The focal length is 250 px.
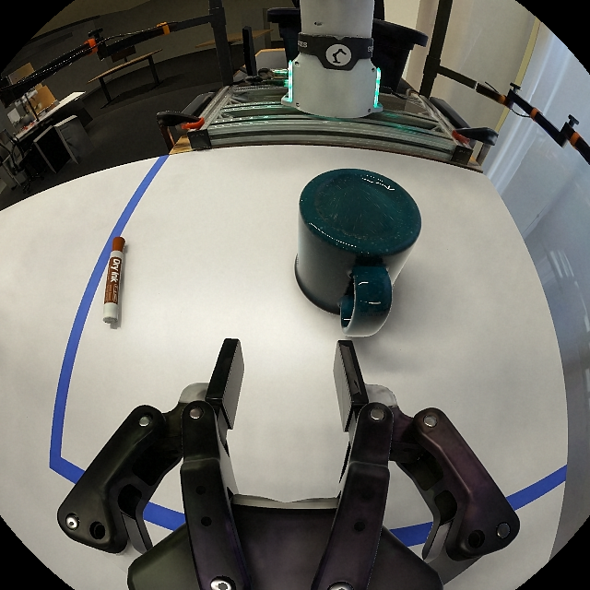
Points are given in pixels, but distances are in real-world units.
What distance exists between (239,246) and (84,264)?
23.8 cm

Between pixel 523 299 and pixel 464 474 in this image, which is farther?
pixel 523 299

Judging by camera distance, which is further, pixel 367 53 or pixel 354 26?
pixel 367 53

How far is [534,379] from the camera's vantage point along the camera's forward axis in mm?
189

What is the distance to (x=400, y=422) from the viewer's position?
7.7cm

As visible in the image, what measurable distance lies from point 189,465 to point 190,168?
1.357 ft

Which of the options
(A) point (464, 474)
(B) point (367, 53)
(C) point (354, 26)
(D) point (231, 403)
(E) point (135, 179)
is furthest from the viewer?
(E) point (135, 179)

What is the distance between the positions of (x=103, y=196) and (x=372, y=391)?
49.6 cm

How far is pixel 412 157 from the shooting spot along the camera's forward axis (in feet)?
1.18

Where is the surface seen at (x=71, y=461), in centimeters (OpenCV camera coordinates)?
(-24.5, 18.2, 15.6)

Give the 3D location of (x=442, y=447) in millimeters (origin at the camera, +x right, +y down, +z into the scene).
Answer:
(47, 48, 60)

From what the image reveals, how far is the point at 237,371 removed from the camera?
10.8cm

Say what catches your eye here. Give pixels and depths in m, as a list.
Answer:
- brown marker (108, 299): 0.226 m
- dark teal mug (348, 232): 0.163 m

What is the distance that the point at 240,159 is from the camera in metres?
0.35

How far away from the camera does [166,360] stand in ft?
0.70

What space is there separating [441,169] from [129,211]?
1.675 ft

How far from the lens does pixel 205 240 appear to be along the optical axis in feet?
0.91

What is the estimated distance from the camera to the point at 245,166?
34.4 centimetres
